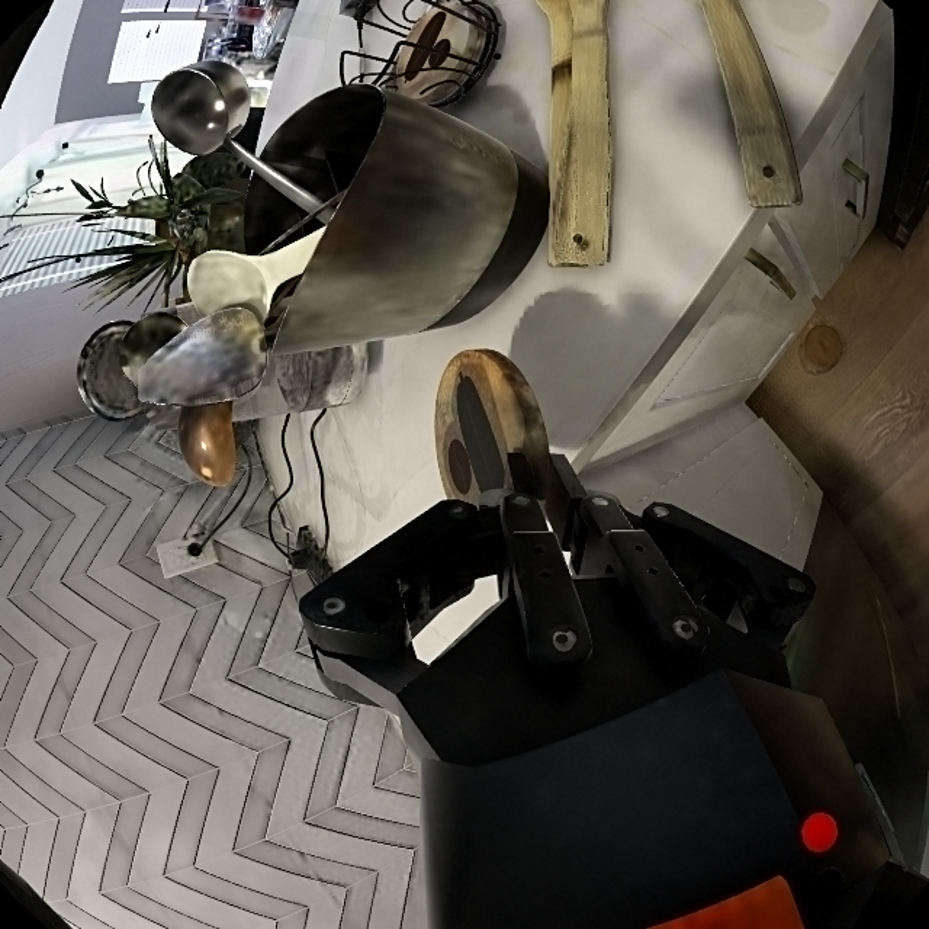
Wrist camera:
Which side of the fingers is the wooden spatula @ 758,92 on, and how far over?
=> 11.6 centimeters right
What left/right and up/down correction puts the wooden utensils @ 595,185 dead ahead of the jaws?
=> 5.0 centimeters right, then 13.6 centimeters up
Say the move that gets the fingers lined up with the metal utensil @ 182,375.
=> 21.7 centimeters left, then 2.9 centimeters up
The metal ladle @ 183,115: nearer than 44 centimeters to the end effector's fingertips? Yes or no?
=> yes
How far must the end effector move forward until its tips are level with the wooden spatula @ 758,92?
=> about 2.6 centimeters
How far forward is the metal utensil @ 182,375, measured from the fingertips along where the gripper points?
=> about 10.0 centimeters
